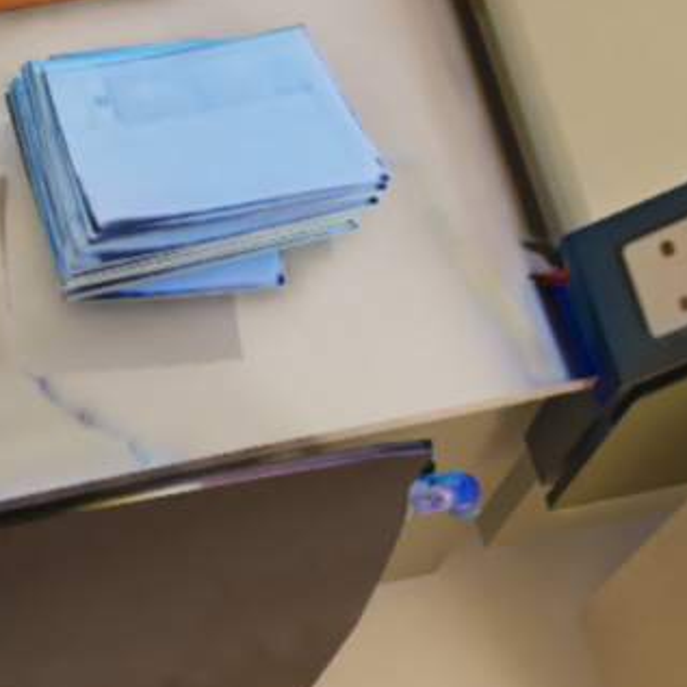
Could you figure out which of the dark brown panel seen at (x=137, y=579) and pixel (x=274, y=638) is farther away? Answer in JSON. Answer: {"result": "pixel (x=274, y=638)"}
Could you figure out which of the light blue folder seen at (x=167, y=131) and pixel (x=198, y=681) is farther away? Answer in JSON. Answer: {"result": "pixel (x=198, y=681)"}
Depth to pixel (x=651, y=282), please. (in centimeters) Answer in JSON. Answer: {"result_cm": 178}
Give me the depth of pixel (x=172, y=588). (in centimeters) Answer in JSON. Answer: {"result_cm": 176}
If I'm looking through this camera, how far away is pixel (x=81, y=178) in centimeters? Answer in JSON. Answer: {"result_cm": 169}
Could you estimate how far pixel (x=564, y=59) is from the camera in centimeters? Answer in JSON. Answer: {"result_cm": 189}
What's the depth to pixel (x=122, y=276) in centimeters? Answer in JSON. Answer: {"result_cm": 175}
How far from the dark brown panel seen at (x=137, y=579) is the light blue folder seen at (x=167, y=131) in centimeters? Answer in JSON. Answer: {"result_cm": 43}
